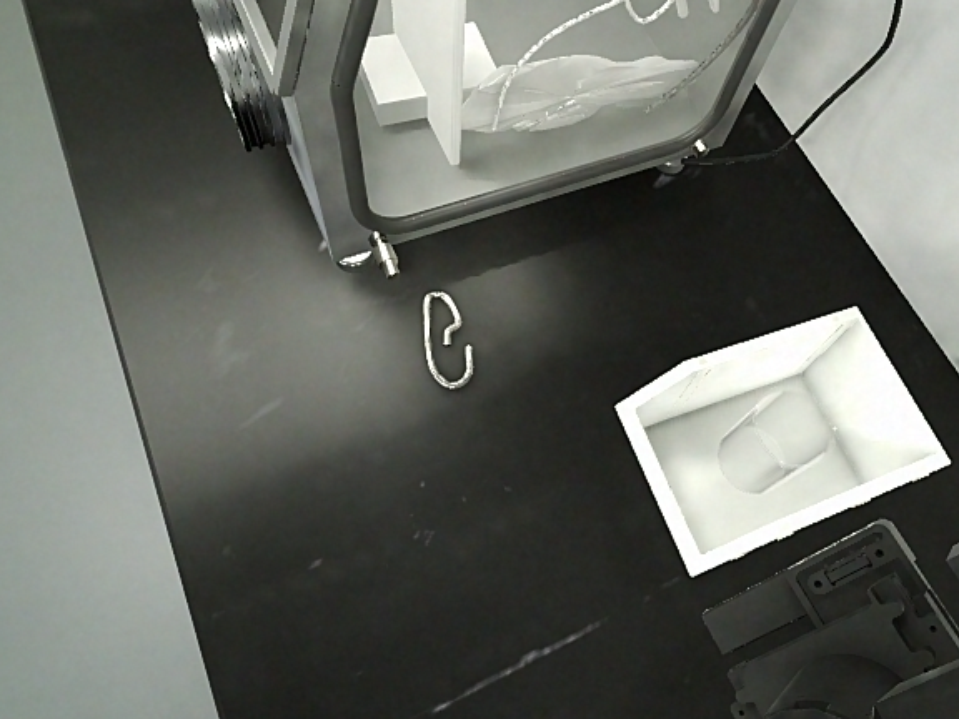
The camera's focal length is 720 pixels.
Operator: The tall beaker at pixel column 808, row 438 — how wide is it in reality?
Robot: 6.4 centimetres.
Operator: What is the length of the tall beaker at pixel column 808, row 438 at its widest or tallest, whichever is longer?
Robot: 11.1 centimetres.
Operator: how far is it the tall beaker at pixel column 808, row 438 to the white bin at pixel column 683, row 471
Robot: 11.3 centimetres.
